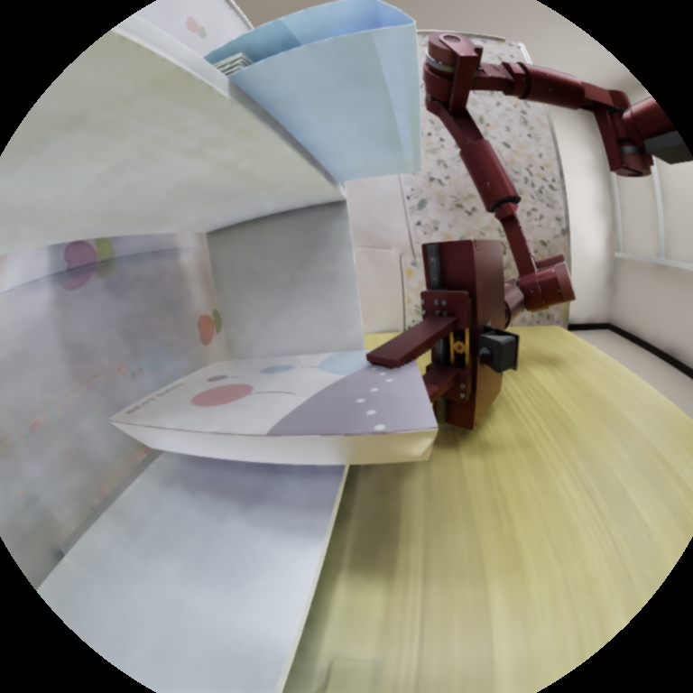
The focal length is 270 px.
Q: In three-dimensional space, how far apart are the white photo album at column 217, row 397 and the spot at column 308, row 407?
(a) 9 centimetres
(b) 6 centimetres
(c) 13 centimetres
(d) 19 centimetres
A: b
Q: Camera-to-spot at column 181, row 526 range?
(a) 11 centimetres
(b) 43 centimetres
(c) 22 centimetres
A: a
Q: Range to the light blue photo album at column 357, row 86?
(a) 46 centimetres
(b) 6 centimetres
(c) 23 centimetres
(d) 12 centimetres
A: b
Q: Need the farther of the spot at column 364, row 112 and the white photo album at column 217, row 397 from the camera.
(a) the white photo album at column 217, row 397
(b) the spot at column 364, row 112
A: a
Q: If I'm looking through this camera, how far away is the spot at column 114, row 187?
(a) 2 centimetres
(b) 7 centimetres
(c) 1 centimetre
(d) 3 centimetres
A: b
